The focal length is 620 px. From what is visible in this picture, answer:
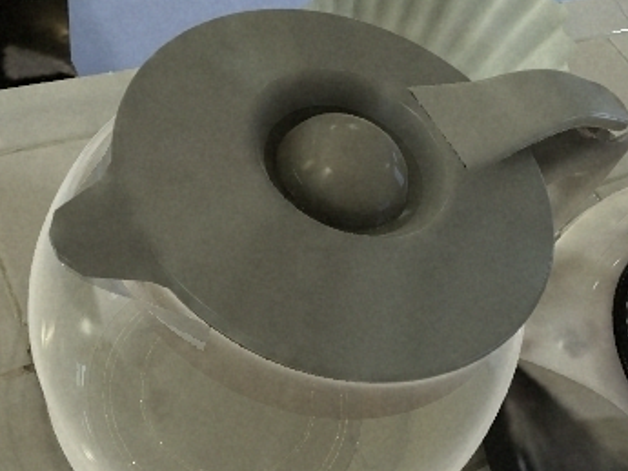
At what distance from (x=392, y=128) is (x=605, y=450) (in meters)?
0.166

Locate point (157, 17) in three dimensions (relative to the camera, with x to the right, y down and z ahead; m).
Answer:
(-0.440, -0.583, 1.784)

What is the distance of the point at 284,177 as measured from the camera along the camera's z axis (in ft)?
0.466

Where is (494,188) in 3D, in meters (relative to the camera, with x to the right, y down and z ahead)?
(0.041, -0.010, 0.153)

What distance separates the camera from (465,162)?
15.2 centimetres

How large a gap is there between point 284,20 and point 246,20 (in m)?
0.010

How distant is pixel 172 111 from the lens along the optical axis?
138mm

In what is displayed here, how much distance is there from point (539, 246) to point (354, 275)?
0.162 feet

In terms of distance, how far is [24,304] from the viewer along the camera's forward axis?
0.254 metres

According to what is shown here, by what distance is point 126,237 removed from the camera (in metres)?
0.119

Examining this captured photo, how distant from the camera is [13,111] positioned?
0.309 m

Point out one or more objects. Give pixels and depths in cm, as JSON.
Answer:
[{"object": "glass coffee carafe", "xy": [284, 215], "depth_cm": 12.8}]

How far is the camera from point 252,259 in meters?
0.122

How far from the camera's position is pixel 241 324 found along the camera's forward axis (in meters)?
0.115
